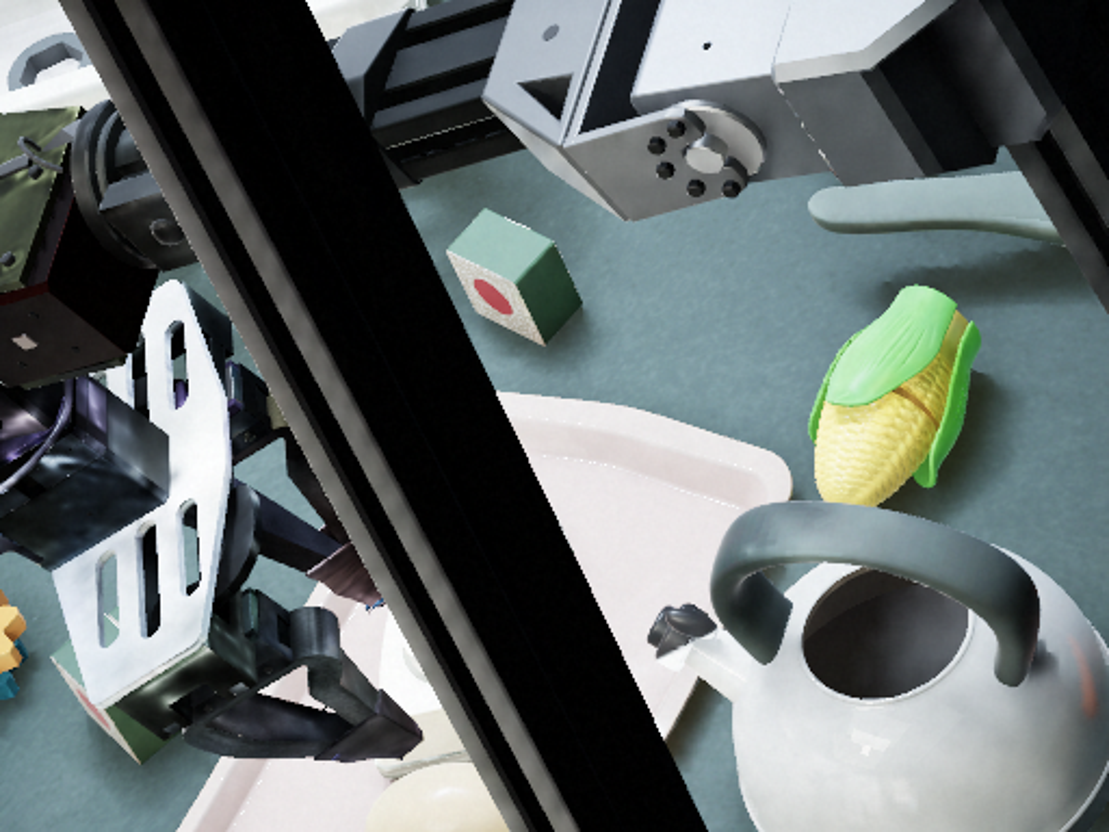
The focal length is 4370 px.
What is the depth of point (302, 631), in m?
1.250
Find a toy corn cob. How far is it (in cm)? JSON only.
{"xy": [865, 393], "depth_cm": 144.8}
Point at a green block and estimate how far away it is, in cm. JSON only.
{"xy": [514, 297], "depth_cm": 154.6}
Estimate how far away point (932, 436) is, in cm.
146.1
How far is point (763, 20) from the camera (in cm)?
98.0
